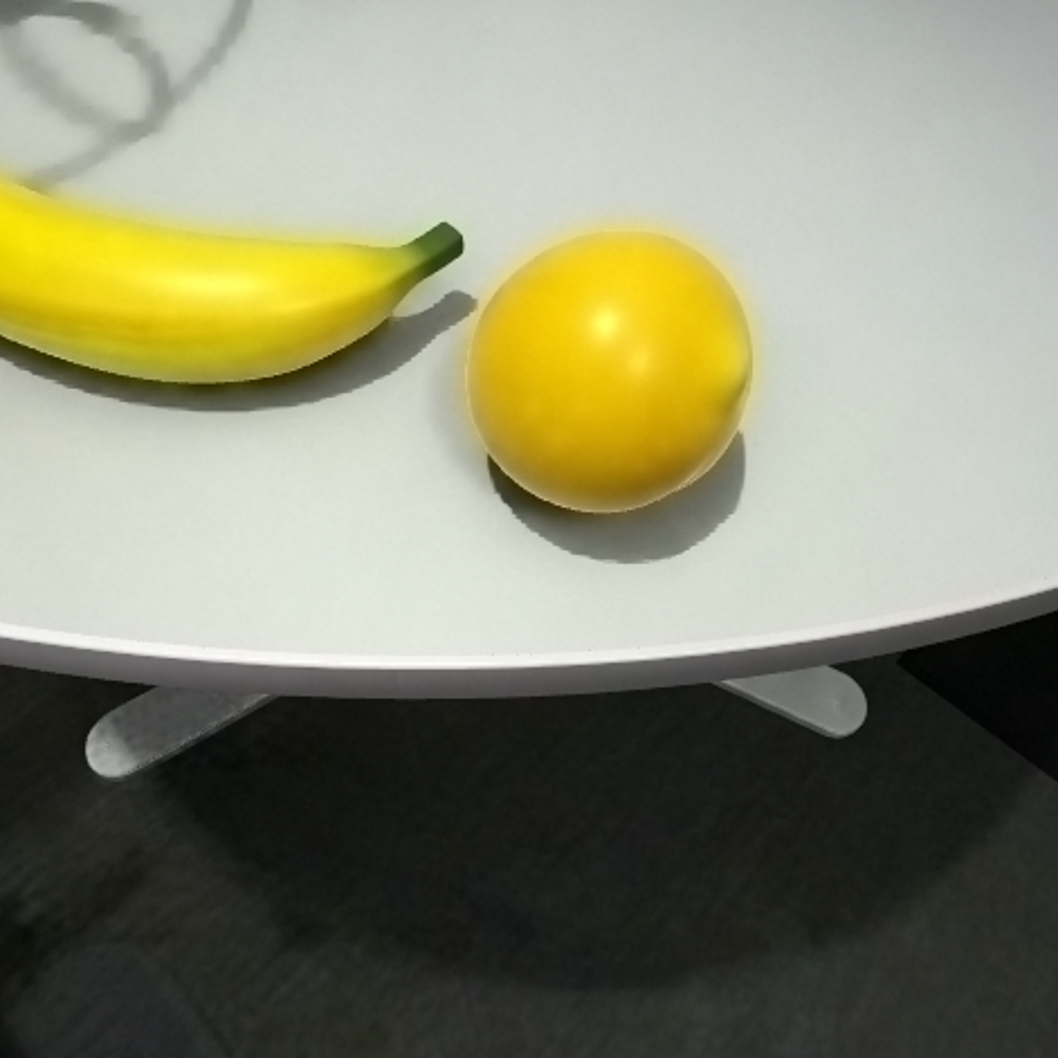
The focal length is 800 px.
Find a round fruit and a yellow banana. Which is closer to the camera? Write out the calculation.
Round fruit: at (652, 405), depth ≈ 14.0 cm
Yellow banana: at (176, 288), depth ≈ 17.1 cm
Depths: 14.0 < 17.1
Closer to the camera: round fruit
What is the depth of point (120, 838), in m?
0.815
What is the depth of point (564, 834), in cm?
84.1
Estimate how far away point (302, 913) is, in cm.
78.4
